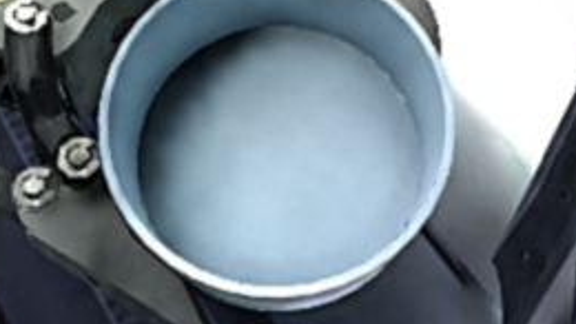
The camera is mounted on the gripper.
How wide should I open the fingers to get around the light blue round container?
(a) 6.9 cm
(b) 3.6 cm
a
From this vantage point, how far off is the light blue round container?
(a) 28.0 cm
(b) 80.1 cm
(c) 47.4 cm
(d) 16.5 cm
d
